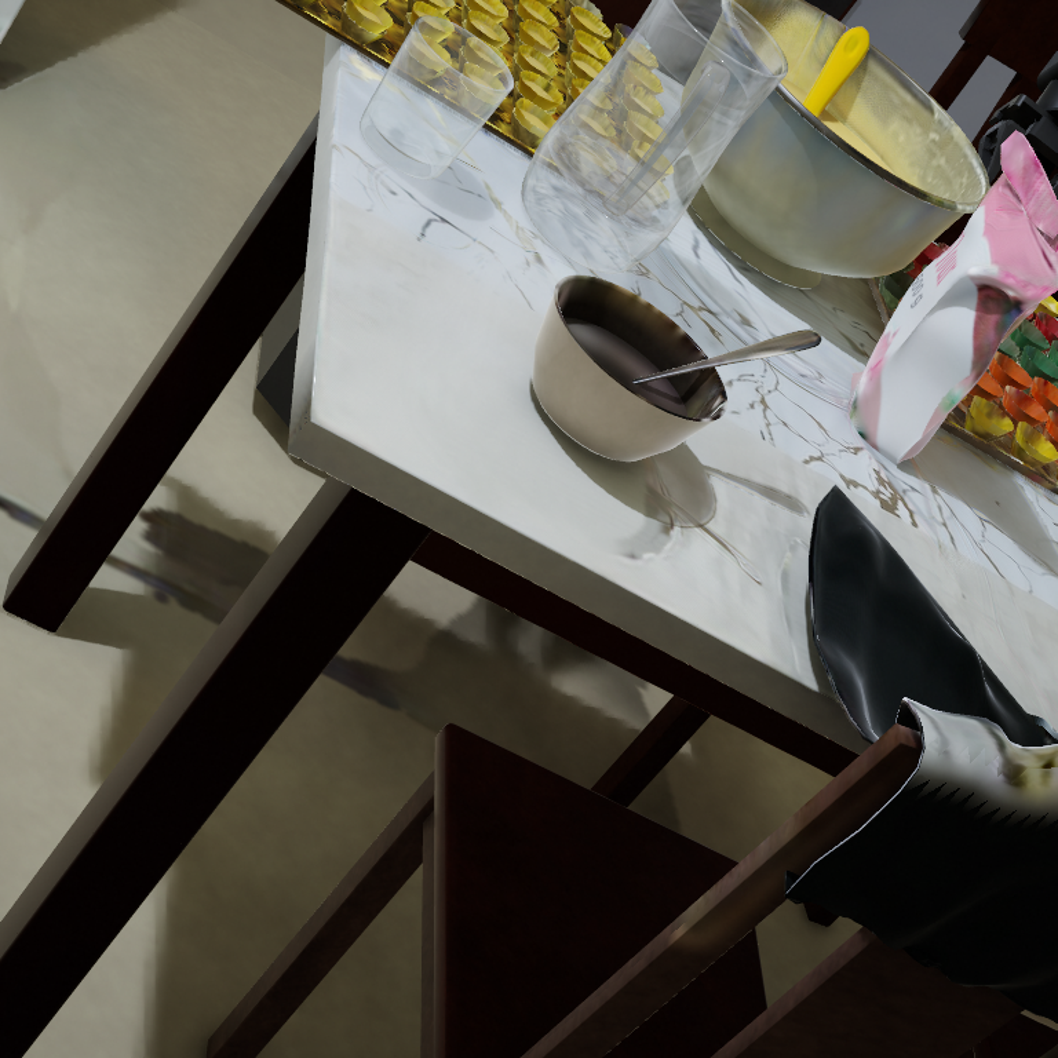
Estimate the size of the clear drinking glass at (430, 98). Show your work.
Real span: about 11.5 cm
Edges: (384, 160), (477, 37)
Span in pixels = sqrt((477 - 384)^2 + (160 - 37)^2) = 154 px
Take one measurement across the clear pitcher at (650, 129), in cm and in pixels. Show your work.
Real span: about 22.6 cm
Edges: (556, 248), (746, 9)
Span in pixels = sqrt((746 - 556)^2 + (248 - 9)^2) = 305 px
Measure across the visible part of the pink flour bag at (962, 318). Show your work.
Real span: about 23.3 cm
Edges: (877, 450), (1050, 184)
Span in pixels = sqrt((1050 - 877)^2 + (450 - 184)^2) = 317 px
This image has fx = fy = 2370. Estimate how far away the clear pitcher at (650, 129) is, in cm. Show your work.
Depth = focal length * real span / span in pixels = 2370 * 22.6 / 305 = 175.6 cm
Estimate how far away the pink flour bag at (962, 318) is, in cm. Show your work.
Depth = focal length * real span / span in pixels = 2370 * 23.3 / 317 = 174.2 cm
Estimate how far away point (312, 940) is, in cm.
195.9
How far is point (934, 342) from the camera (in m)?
1.768
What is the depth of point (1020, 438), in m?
1.933
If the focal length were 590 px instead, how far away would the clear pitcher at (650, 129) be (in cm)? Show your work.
Depth = focal length * real span / span in pixels = 590 * 22.6 / 305 = 43.7 cm
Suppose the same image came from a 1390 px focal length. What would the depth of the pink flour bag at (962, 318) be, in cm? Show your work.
Depth = focal length * real span / span in pixels = 1390 * 23.3 / 317 = 102.2 cm
